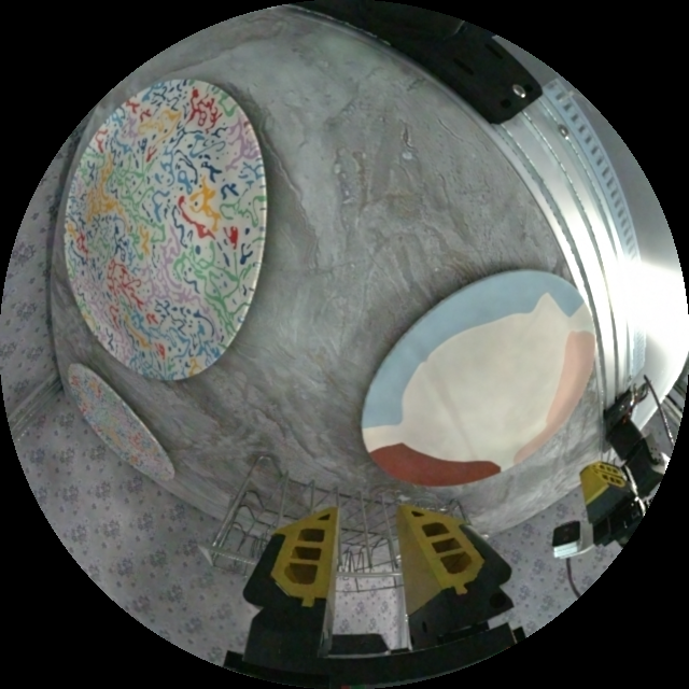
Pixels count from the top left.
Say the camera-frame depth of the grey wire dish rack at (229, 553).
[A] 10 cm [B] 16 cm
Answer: [A] 10 cm
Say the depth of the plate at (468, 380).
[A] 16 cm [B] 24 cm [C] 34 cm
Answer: [A] 16 cm
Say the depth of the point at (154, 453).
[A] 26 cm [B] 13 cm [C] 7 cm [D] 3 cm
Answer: [A] 26 cm
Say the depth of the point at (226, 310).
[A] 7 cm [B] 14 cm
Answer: [B] 14 cm
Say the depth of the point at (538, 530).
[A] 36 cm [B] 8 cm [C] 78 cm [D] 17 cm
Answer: [A] 36 cm
